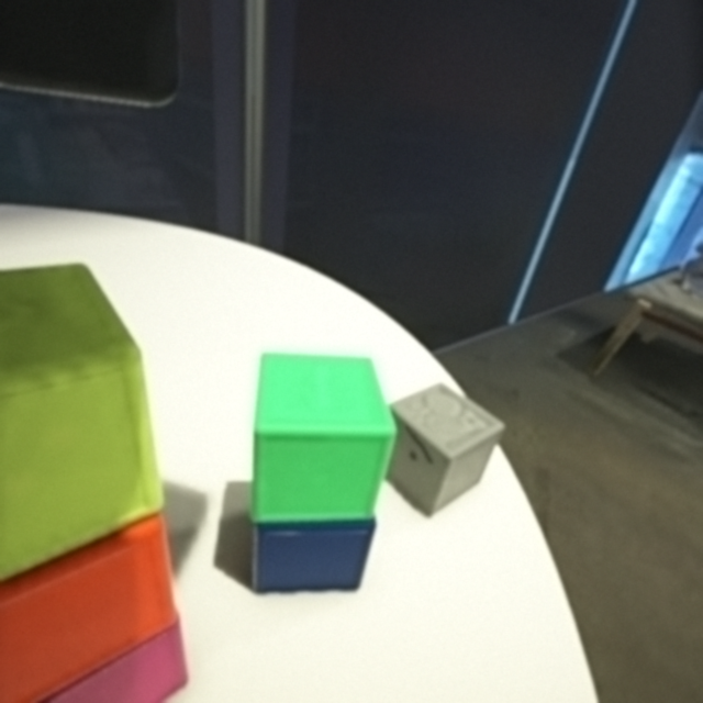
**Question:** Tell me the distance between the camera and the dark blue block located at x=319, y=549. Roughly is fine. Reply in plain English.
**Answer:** From the lens, the dark blue block located at x=319, y=549 is about 19 cm away.

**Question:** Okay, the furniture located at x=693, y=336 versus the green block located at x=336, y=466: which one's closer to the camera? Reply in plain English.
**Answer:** Comparing the furniture located at x=693, y=336 and the green block located at x=336, y=466, the smaller distance from the camera belongs to the green block.

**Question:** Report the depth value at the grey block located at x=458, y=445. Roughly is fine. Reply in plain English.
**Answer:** The grey block located at x=458, y=445 has a depth from the camera of 23 cm.

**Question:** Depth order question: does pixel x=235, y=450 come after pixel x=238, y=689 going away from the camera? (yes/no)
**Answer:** Yes

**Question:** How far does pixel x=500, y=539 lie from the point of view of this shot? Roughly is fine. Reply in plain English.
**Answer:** Pixel x=500, y=539 is at a depth of 25 cm.

